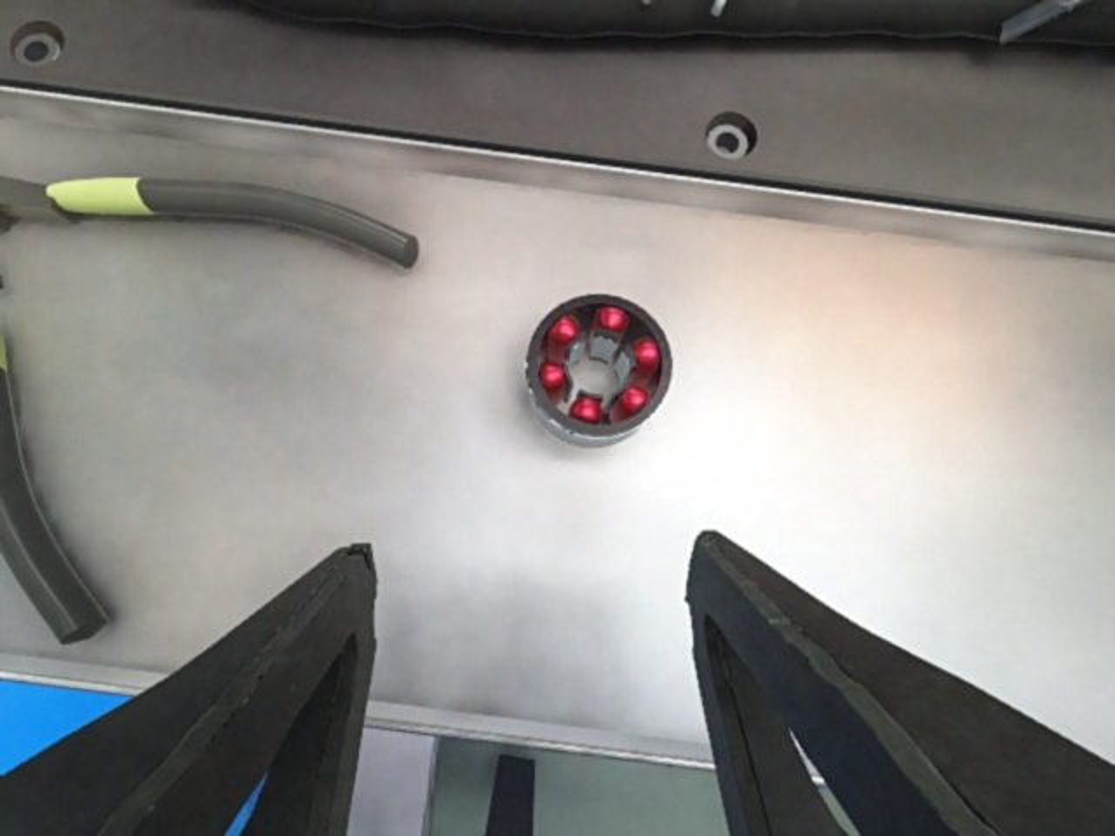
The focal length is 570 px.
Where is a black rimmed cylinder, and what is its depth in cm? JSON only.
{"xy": [577, 427], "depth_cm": 13.3}
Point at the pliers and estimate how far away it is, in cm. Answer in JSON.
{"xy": [305, 209], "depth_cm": 15.4}
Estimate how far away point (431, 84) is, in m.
0.159
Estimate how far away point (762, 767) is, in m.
0.078
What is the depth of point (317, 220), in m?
0.155
